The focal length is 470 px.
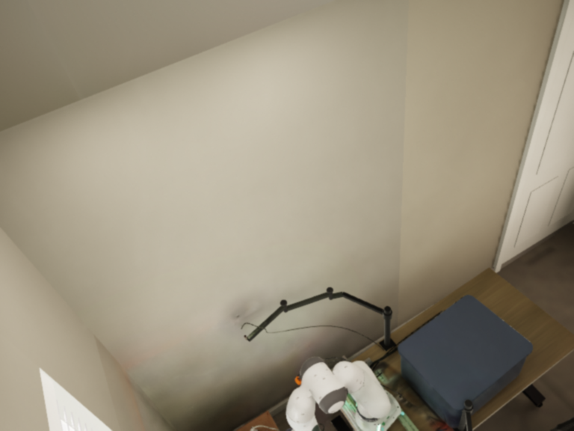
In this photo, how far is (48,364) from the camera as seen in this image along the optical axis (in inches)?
50.03

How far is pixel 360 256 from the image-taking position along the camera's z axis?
2548mm

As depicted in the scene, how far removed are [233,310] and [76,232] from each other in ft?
3.02

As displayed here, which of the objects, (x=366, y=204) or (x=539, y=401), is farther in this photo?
(x=539, y=401)

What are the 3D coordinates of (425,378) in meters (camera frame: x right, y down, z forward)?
(0.628, 0.739, 2.111)

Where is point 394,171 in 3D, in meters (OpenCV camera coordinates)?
(0.519, -0.211, 2.255)

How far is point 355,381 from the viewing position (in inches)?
70.18

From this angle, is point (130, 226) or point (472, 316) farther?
point (472, 316)

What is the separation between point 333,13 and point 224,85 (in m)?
0.45

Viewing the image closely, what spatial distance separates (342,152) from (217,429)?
195.3 cm

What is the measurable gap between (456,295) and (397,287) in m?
0.40

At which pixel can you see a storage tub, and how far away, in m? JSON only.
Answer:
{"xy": [490, 353], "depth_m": 2.140}

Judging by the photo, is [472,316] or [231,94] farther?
[472,316]

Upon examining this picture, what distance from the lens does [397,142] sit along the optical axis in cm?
213.8

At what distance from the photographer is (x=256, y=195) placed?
1.90m

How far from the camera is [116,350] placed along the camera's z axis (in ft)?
6.66

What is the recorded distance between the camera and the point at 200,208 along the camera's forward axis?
1.79 meters

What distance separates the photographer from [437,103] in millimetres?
2118
